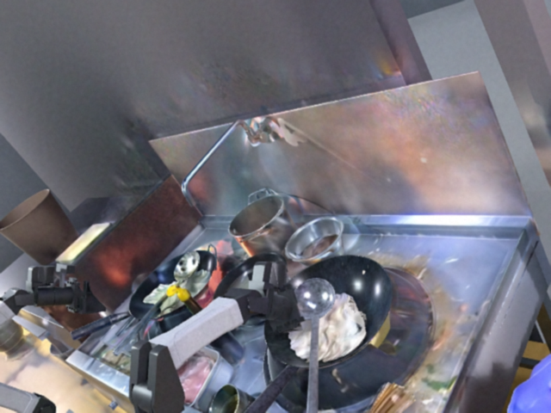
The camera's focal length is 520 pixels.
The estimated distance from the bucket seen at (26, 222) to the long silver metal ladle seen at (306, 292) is 1.81 m.
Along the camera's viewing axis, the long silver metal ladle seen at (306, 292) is 1.48 m out.
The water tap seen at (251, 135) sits 1.67 m from the camera.
